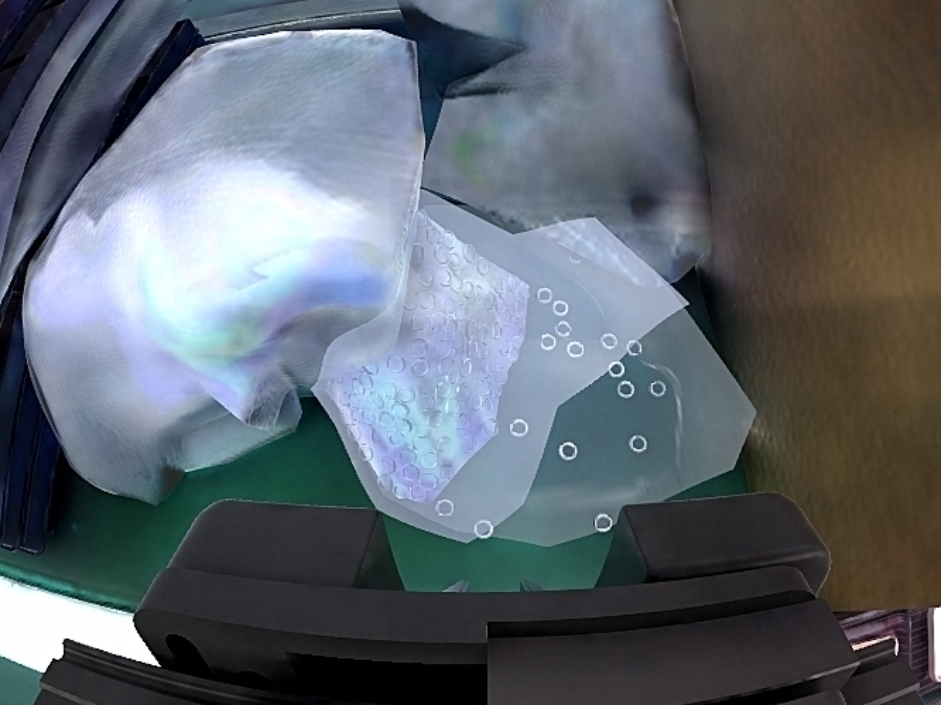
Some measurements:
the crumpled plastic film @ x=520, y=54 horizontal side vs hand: Right.
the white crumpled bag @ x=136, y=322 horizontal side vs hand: Left.
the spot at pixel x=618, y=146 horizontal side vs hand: Right.
